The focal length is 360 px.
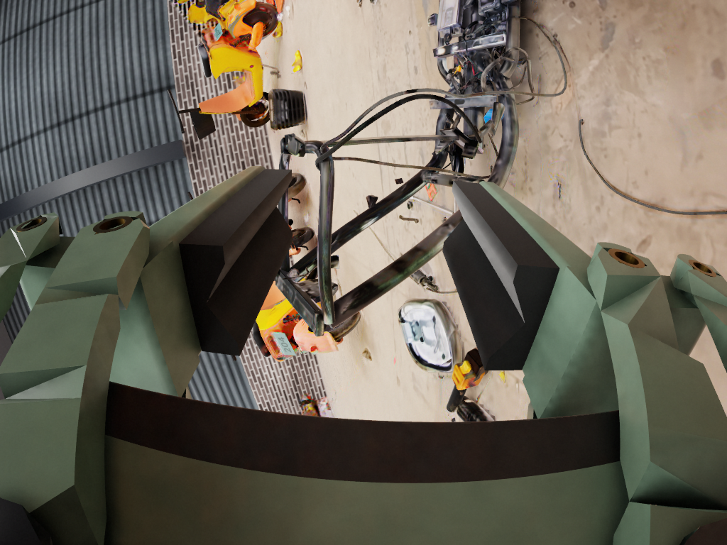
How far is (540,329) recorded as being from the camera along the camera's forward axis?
5.5cm

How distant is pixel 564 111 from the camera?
1.757ft

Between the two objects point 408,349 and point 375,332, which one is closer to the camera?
point 408,349

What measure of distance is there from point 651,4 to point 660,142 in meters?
0.208

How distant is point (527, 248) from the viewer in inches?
2.22

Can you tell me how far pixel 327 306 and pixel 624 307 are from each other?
47.8cm

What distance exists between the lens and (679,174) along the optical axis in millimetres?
366

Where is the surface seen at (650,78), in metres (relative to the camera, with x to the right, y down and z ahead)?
(0.414, -0.280, 0.356)

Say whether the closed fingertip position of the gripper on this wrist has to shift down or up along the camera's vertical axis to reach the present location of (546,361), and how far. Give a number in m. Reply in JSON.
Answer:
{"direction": "down", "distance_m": 0.032}

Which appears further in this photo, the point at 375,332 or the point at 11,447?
the point at 375,332

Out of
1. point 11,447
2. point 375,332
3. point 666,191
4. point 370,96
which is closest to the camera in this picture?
point 11,447

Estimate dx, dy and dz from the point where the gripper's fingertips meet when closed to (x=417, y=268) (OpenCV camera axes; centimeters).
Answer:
(7.9, 1.2, 44.6)

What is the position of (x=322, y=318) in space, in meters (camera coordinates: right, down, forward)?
(-0.058, 0.065, 0.513)

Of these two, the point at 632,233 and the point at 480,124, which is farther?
the point at 480,124

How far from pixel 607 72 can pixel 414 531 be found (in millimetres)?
647

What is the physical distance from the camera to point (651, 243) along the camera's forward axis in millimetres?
444

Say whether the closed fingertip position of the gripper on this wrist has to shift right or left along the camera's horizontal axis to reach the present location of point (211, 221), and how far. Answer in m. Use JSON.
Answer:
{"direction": "left", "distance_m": 0.028}

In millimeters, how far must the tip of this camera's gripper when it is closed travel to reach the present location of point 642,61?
559

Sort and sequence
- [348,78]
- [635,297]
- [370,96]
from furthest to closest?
[348,78] > [370,96] > [635,297]

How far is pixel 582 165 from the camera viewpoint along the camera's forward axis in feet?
1.770

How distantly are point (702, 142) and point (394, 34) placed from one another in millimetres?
952

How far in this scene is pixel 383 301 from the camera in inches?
70.30

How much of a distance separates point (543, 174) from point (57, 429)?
75.2cm

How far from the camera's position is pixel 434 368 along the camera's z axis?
1.272 metres

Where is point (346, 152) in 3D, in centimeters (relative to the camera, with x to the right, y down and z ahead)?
(-8.2, -58.8, 172.3)

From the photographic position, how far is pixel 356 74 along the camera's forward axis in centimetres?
134.4
